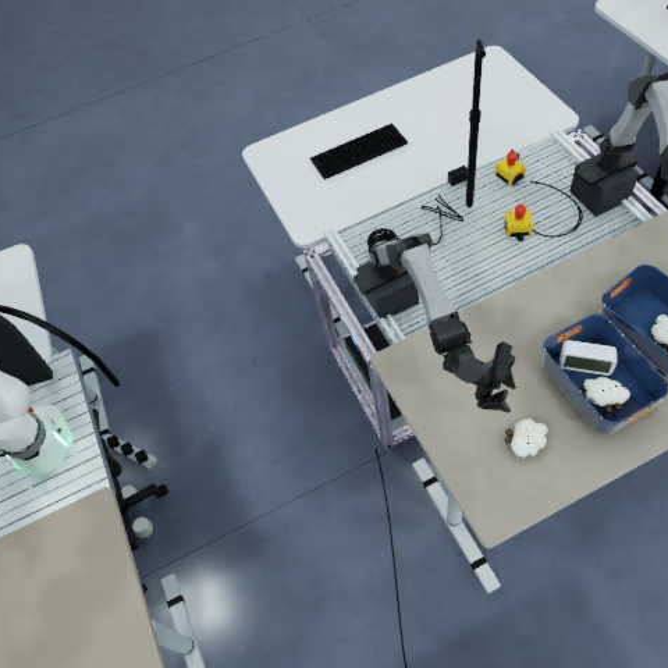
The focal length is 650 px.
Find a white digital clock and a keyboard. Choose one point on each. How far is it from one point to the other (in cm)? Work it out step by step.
White digital clock: pixel (607, 362), depth ≈ 167.1 cm
Keyboard: pixel (368, 149), depth ≈ 248.8 cm
Gap across the image ≈ 97.5 cm
Depth gap = 248.8 − 167.1 = 81.7 cm
Total distance = √(gap across the image² + depth gap²) = √(97.5² + 81.7²) = 127.2 cm
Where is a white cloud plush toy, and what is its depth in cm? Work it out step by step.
Pixel: (532, 440)
Edge pixels: (512, 448), (545, 424)
Apparent size = √((545 − 512)² + (448 − 424)²) = 41 px
True size ≈ 10.6 cm
Depth = focal length × true size ÷ apparent size = 650 × 10.6 ÷ 41 = 168.0 cm
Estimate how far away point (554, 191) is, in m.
2.259
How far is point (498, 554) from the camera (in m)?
2.377
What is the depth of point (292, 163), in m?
2.522
